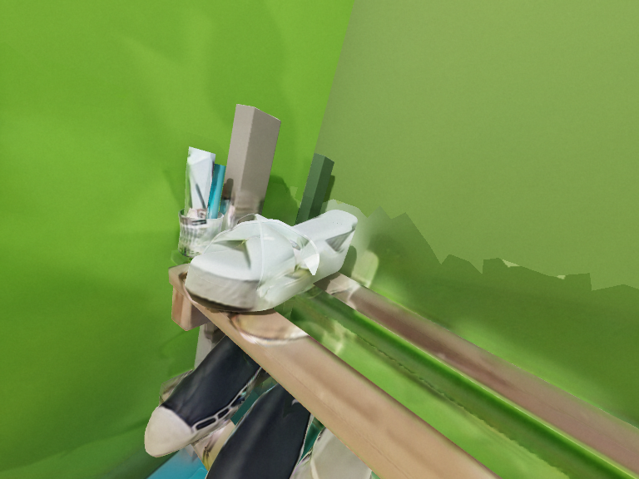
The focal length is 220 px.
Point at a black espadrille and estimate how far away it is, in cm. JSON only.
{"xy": [188, 413], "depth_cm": 25.1}
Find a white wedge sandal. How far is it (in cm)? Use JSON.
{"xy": [285, 251], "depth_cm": 22.4}
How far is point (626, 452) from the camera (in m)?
0.187
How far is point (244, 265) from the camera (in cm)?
21.1
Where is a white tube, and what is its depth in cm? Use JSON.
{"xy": [195, 173], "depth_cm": 25.2}
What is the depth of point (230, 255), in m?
0.220
